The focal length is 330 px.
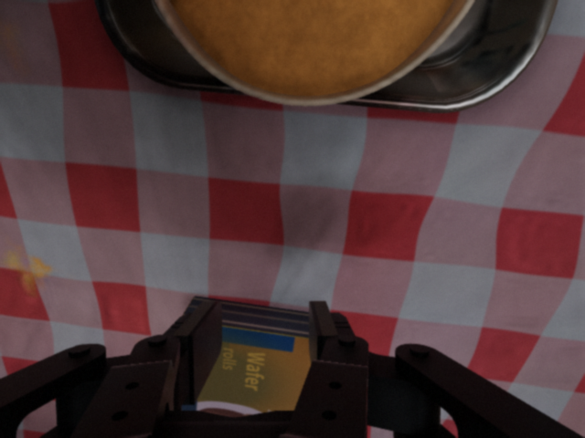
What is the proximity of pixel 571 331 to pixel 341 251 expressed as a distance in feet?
0.52

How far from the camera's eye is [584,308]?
0.20m

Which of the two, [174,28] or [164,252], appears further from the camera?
[164,252]

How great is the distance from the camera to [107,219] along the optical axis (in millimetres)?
209

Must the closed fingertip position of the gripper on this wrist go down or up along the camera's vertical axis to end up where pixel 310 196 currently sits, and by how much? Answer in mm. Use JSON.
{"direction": "up", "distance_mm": 58}

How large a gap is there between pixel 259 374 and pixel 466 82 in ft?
0.66

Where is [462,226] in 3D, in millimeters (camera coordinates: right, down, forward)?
(99, 5, 192)

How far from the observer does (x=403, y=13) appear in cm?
11.9

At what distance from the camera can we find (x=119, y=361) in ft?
0.30

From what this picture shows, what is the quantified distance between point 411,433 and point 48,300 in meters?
0.25

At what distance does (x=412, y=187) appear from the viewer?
0.611 feet

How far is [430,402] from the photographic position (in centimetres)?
8.3

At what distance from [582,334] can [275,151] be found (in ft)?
0.74

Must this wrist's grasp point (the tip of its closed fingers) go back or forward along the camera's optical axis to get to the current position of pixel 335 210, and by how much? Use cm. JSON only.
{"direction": "forward", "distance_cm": 6.2}

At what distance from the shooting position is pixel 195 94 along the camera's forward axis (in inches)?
6.98

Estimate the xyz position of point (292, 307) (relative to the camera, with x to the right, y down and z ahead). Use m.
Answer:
(0.000, 0.059, 0.222)

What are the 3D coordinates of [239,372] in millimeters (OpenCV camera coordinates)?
(-34, 99, 213)

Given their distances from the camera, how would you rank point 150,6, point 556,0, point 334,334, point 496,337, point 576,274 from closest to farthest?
point 334,334
point 556,0
point 150,6
point 576,274
point 496,337

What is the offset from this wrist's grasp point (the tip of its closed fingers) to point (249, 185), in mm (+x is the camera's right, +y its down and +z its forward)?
(-14, -64, 60)

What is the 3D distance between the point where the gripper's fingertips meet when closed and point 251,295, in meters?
0.09

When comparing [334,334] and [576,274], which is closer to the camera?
[334,334]

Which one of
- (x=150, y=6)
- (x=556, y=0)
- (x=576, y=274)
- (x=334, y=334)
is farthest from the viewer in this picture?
(x=576, y=274)

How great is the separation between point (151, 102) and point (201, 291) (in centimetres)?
12.1

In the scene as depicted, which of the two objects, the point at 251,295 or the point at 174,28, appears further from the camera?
the point at 251,295

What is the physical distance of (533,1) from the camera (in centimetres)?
13.9

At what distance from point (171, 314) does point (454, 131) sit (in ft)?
0.70

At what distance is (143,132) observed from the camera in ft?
0.61
